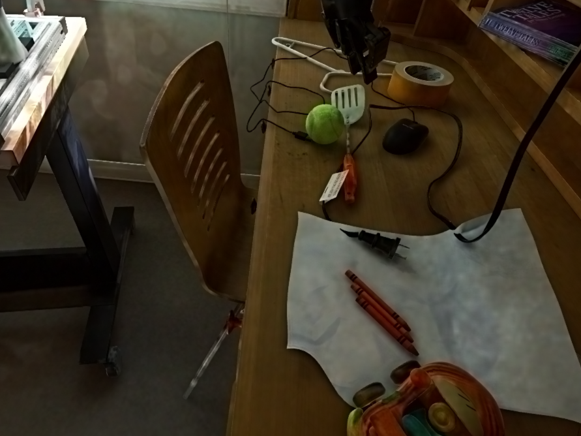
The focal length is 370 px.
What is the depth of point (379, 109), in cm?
72.4
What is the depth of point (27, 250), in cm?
101.2
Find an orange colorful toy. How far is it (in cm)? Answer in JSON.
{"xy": [471, 433], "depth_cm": 25.8}
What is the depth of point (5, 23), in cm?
64.4
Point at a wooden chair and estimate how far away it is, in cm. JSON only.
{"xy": [180, 149], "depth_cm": 67.0}
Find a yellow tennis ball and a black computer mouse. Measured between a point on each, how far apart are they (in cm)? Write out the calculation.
Yellow tennis ball: at (317, 121), depth ≈ 57.9 cm
Black computer mouse: at (409, 141), depth ≈ 60.6 cm
Difference in the image plane ≈ 15.7 cm
Depth difference = 60.6 - 57.9 = 2.7 cm
Total distance = √(difference in the image plane² + depth difference²) = √(15.7² + 2.7²) = 15.9 cm
